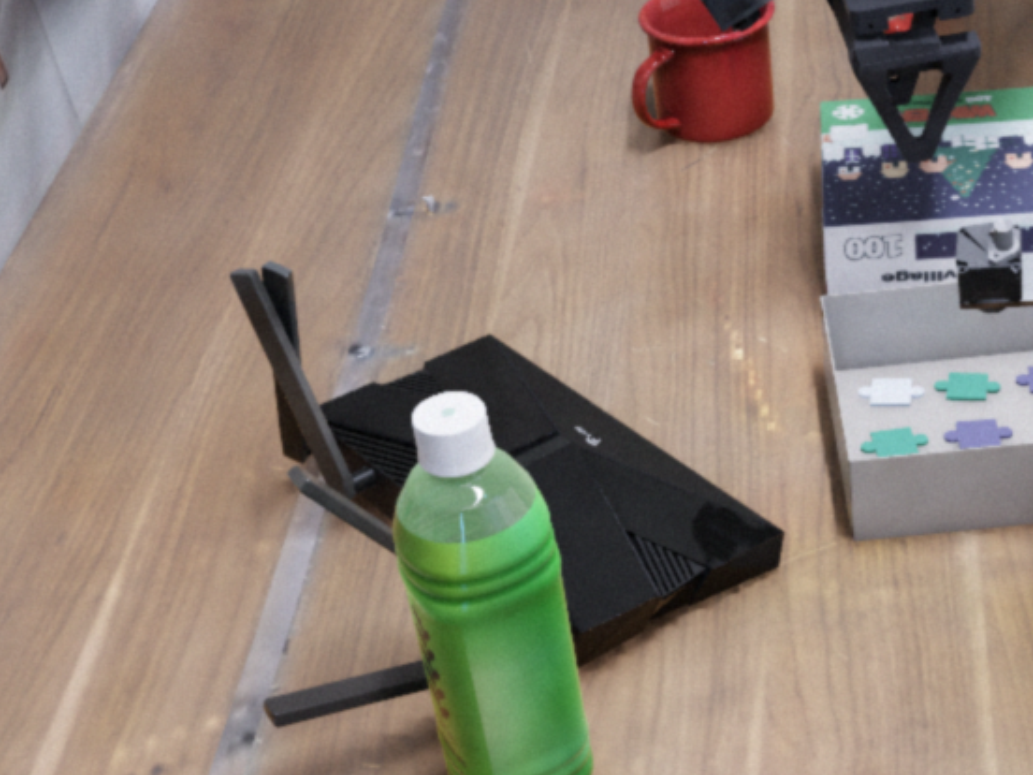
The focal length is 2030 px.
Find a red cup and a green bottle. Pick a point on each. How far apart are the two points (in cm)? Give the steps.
Red cup: at (695, 94), depth ~ 135.9 cm
Green bottle: at (506, 702), depth ~ 86.4 cm
Gap in the image plane ~ 38.1 cm
Depth gap = 135.9 - 86.4 = 49.5 cm
Straight-line distance = sqrt(gap in the image plane**2 + depth gap**2) = sqrt(38.1**2 + 49.5**2) = 62.5 cm
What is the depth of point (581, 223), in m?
1.32
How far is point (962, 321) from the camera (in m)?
1.14
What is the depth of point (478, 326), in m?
1.24
